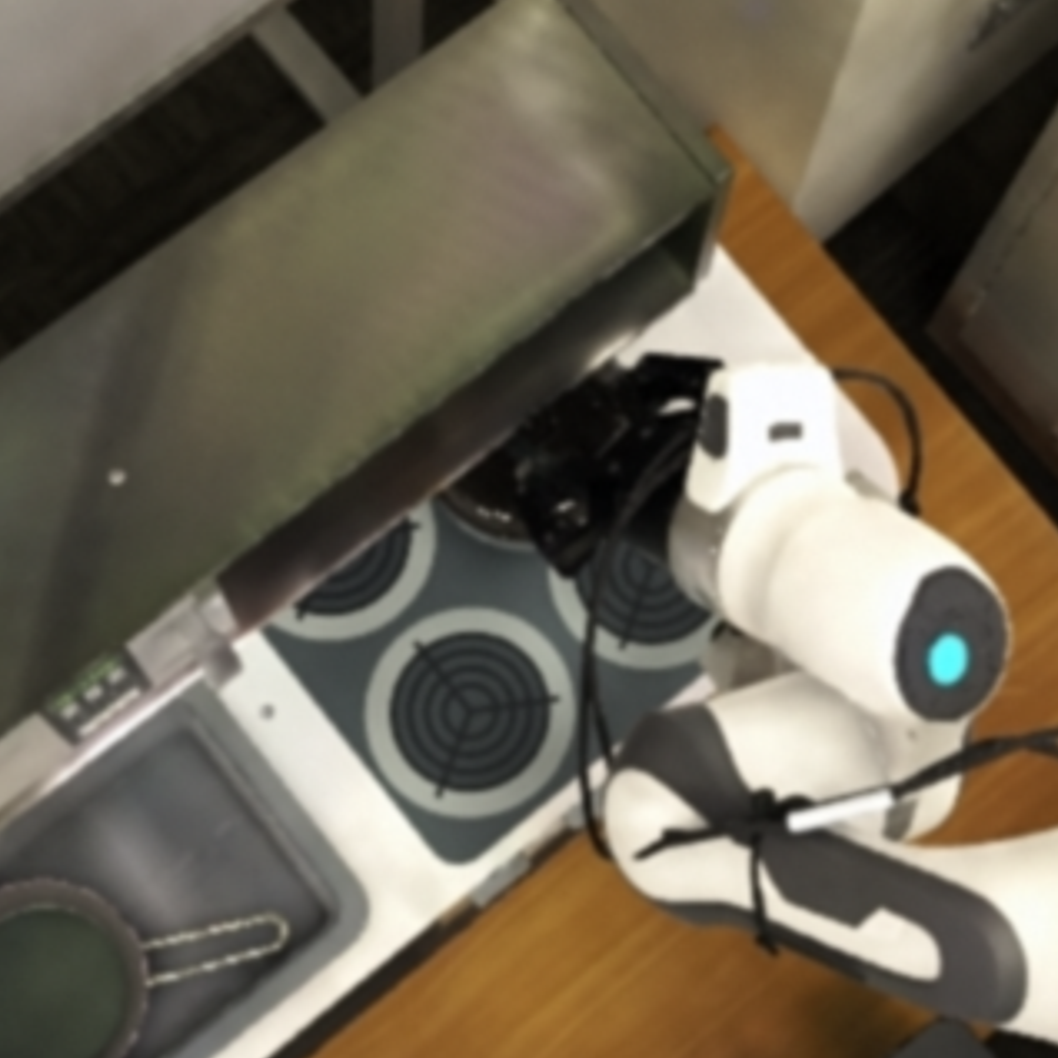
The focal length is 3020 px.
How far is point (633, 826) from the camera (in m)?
1.39
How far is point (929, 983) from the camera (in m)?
1.29
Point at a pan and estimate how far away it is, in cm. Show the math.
Position in the image: (4, 986)
Edge pixels: (29, 878), (139, 1027)
Size in the image = √((139 - 29)² + (1027 - 878)²) = 185 px
Physical size ≈ 10.4 cm
Distance from the camera = focal length · physical size / size in the image = 3020 · 10.4 / 185 = 169.8 cm
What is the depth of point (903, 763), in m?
1.42
